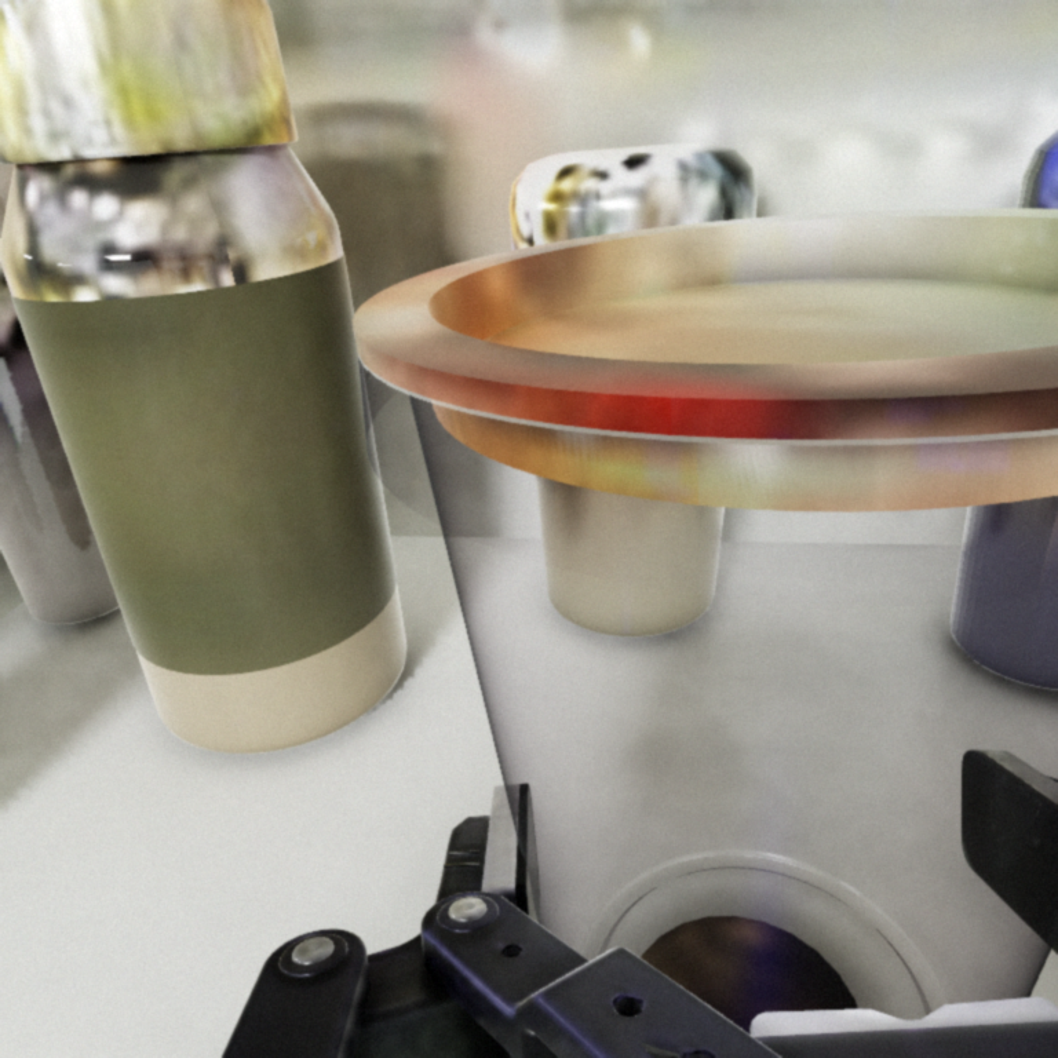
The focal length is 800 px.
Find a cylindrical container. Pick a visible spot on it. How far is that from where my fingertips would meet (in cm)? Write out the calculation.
Where the fingertips would meet: at (728, 794), depth ≈ 15.6 cm
Cylindrical container: at (175, 345), depth ≈ 16.9 cm
Forward = object depth − fingertip depth = 16.9 − 15.6 = 1.3 cm
Right of the fingertips ≈ -11.4 cm
Down from the fingertips ≈ -9.1 cm
Straight-line distance = √(forward² + right² + down²) = √(1.3² + (-11.4)² + (-9.1)²) = 14.6 cm
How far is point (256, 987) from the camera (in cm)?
9.1
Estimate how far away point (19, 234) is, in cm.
16.7
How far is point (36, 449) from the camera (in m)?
0.260
